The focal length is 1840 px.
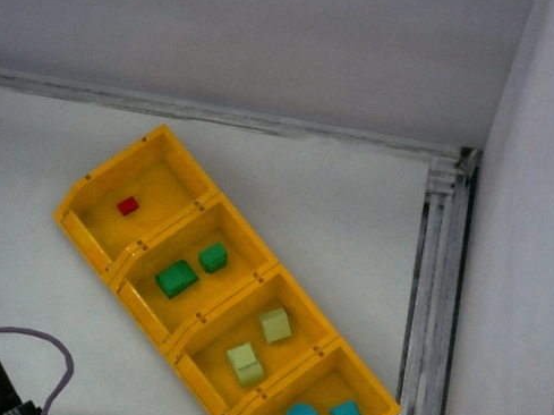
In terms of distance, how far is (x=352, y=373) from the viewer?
2283 millimetres

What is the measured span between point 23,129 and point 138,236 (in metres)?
0.218

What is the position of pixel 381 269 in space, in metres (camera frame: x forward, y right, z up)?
(2.386, 0.135, -0.080)

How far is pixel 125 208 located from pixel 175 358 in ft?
0.735

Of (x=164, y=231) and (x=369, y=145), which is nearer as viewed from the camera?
(x=164, y=231)

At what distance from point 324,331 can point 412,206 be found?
243mm

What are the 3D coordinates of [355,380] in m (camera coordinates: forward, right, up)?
(2.292, 0.098, -0.216)

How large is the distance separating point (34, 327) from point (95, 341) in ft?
0.263

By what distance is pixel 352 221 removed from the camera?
241.1cm

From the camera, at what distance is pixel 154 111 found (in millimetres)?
2484

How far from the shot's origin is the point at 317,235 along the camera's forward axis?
240.1 cm

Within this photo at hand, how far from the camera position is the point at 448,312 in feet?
7.936

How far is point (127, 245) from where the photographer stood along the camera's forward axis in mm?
2383

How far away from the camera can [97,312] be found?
7.707 feet

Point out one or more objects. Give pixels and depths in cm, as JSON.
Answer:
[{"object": "yellow container", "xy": [151, 307], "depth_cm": 235.1}, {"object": "yellow bin", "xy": [213, 345], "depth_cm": 233.4}]

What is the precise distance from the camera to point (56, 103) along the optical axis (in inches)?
96.86

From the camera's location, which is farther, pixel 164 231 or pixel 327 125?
pixel 327 125

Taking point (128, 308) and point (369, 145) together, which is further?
point (369, 145)
